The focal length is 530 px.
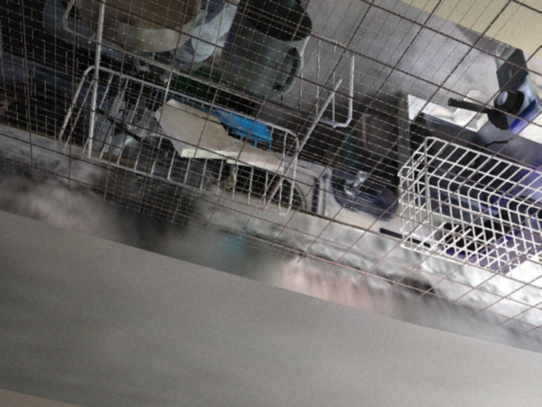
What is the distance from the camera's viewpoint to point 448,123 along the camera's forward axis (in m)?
1.720

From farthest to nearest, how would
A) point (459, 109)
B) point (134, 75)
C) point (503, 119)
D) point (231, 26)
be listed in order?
point (459, 109)
point (503, 119)
point (134, 75)
point (231, 26)

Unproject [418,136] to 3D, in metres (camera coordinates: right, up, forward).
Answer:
(0.466, 0.210, 1.656)

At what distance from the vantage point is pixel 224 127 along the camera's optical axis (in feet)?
7.719

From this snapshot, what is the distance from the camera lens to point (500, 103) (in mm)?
1305

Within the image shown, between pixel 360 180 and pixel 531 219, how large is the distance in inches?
17.76

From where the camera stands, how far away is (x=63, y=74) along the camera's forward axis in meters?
1.249

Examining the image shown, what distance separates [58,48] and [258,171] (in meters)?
1.487

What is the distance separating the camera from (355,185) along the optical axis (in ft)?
4.836

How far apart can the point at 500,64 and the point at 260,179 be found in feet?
2.384

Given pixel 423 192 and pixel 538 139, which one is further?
pixel 423 192

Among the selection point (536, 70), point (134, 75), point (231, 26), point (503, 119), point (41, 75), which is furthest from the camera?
point (503, 119)

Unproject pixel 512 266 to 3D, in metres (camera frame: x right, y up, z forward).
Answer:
(0.688, -0.180, 1.495)

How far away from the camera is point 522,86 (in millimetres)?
1302

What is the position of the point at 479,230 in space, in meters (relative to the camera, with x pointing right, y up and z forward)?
(0.606, -0.077, 1.526)

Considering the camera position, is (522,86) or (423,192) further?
(423,192)

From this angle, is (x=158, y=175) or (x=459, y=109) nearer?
(x=158, y=175)

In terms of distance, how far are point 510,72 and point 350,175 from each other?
1.630 feet

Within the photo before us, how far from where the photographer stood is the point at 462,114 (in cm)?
181.8

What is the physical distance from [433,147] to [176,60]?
36.91 inches

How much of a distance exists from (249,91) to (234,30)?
0.071 m

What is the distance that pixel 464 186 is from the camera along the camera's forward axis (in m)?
1.562

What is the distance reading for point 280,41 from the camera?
1.760 ft
